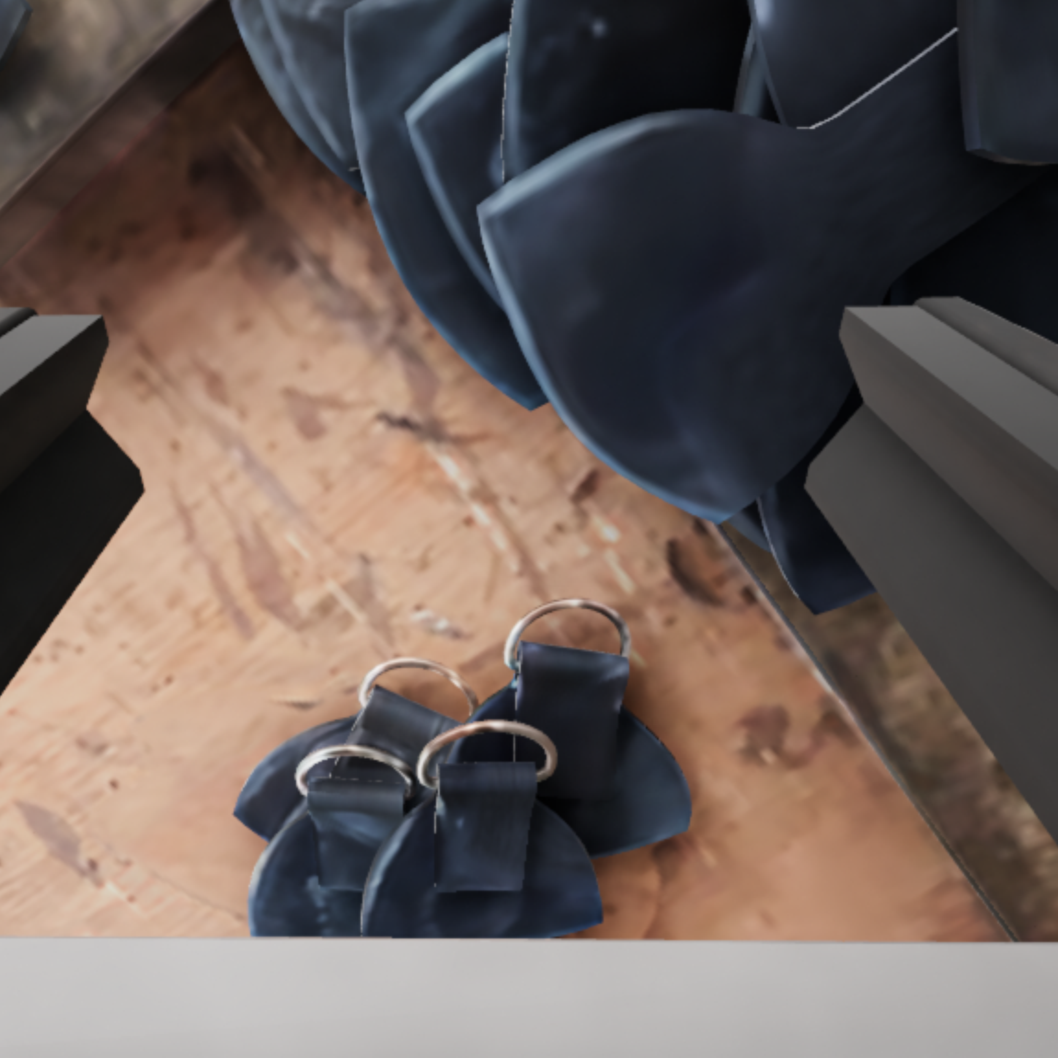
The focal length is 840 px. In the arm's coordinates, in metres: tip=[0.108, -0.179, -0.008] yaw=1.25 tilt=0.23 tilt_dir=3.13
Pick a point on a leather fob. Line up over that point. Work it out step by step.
Leather fob: pixel (543, 880)
Where the gripper would land: (479, 347)
Offset right in the image ≈ 0.010 m
Offset up in the image ≈ -0.109 m
Image right, in the arm's axes = (cos(yaw), sin(yaw)) = (cos(1.25), sin(1.25)) = (0.315, 0.949)
Image up, in the arm's axes = (-sin(yaw), cos(yaw)) = (-0.949, 0.315)
Move = offset right × image right + offset up × image up = 0.010 × (0.315, 0.949) + (-0.109) × (-0.949, 0.315) = (0.107, -0.025) m
New position = tip + move = (0.108, -0.179) + (0.107, -0.025) = (0.215, -0.204) m
Distance to move = √(0.107² + (-0.025)²) = 0.110 m
Already lined up (within 0.02 m)? 0.110 ≥ 0.02, so no
